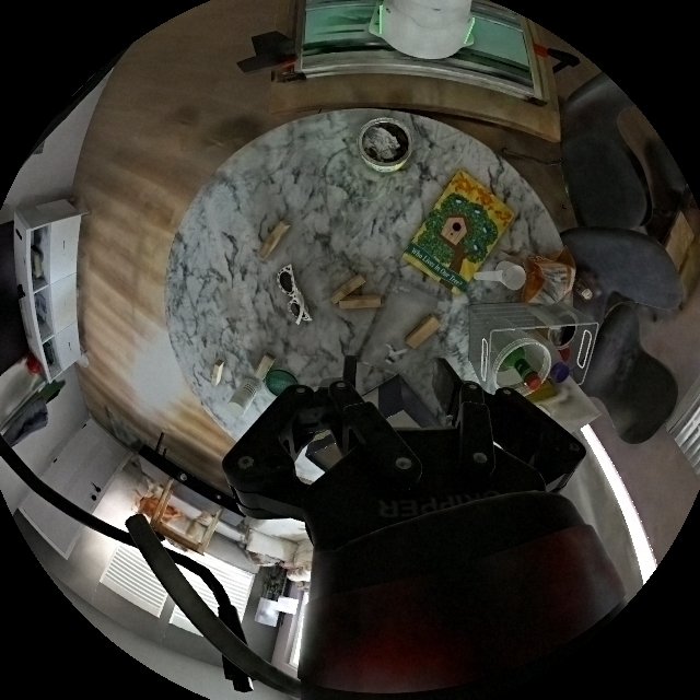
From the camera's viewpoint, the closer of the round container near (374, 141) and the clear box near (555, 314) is the round container.
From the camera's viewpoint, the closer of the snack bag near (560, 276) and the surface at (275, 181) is the snack bag near (560, 276).
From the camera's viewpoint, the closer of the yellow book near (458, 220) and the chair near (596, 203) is the yellow book.
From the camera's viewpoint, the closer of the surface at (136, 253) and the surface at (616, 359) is the surface at (616, 359).
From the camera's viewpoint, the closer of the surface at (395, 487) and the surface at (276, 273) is the surface at (395, 487).
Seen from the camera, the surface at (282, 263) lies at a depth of 47cm.
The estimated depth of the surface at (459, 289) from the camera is 45cm.
